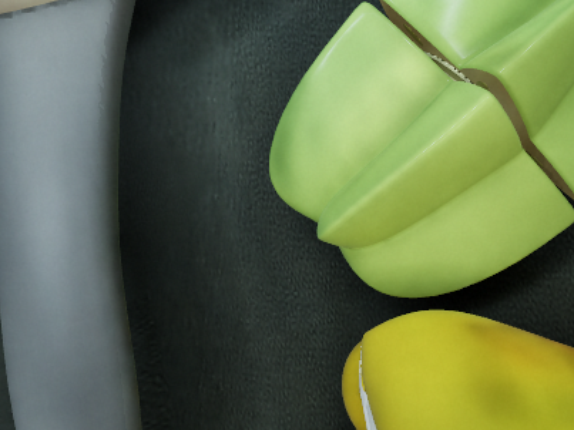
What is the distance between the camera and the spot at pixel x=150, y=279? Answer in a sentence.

The camera depth at the spot at pixel x=150, y=279 is 5.8 in.

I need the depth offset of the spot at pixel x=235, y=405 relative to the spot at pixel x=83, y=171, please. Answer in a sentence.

Taking the spot at pixel x=83, y=171 as the reference, the spot at pixel x=235, y=405 is farther away by 1.2 in.

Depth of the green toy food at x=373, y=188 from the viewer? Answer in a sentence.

The green toy food at x=373, y=188 lies at roughly 4.1 in from the camera.

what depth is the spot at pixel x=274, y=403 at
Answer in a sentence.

The distance from the camera to the spot at pixel x=274, y=403 is 5.7 in.

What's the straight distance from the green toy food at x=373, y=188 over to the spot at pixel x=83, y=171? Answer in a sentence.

The vector from the green toy food at x=373, y=188 to the spot at pixel x=83, y=171 has a length of 1.9 in.

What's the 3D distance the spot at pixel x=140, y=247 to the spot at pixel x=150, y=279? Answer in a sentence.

The distance of the spot at pixel x=140, y=247 from the spot at pixel x=150, y=279 is about 0.3 in.

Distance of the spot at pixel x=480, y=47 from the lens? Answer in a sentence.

The distance from the camera to the spot at pixel x=480, y=47 is 4.4 in.

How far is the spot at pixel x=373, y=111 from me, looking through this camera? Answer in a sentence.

The range from the camera to the spot at pixel x=373, y=111 is 4.4 in.

